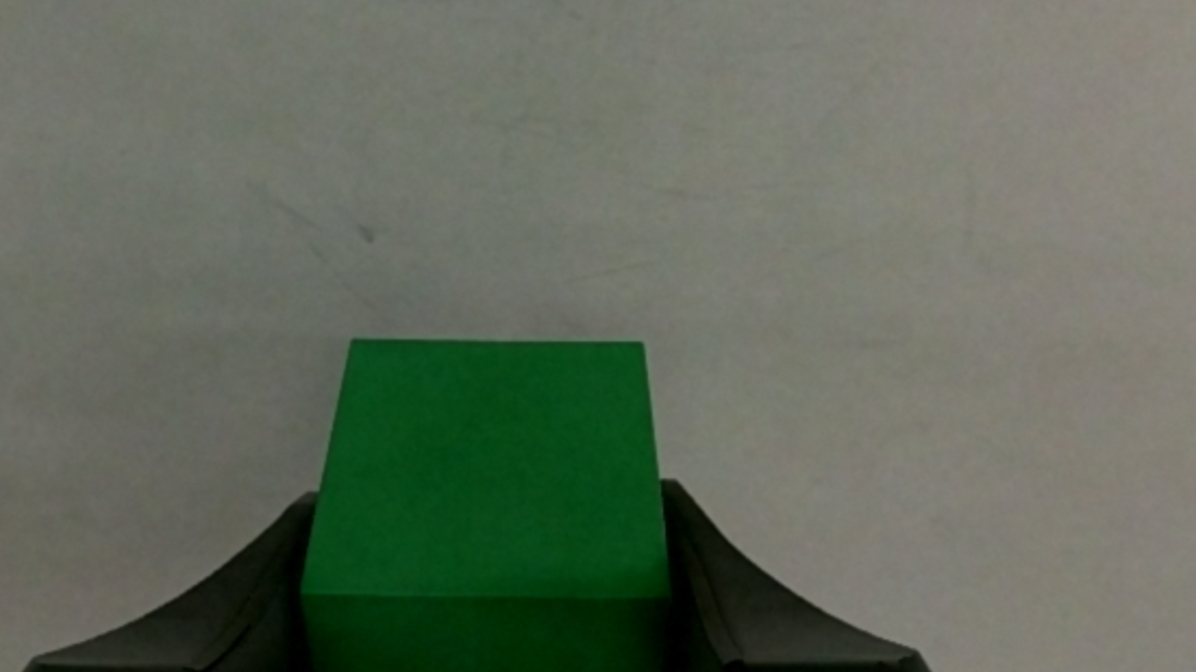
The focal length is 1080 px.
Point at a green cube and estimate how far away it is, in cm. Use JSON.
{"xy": [425, 557], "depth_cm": 14.8}
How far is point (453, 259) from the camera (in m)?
0.231
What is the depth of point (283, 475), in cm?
27.2
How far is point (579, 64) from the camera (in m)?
0.203
